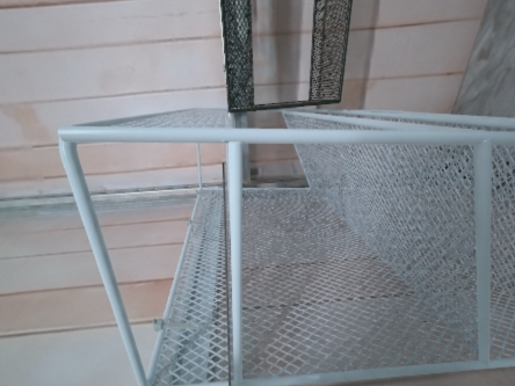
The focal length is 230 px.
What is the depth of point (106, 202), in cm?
42.0
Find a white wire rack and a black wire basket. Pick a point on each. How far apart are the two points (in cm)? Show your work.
White wire rack: at (120, 128), depth ≈ 6.1 cm
Black wire basket: at (349, 1), depth ≈ 22.2 cm
Offset across the image ≈ 23.4 cm
Depth offset = 22.2 - 6.1 = 16.1 cm
Distance = √(offset across the image² + depth offset²) = √(23.4² + 16.1²) = 28.4 cm
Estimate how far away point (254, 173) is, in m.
0.43
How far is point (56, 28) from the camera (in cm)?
33.8
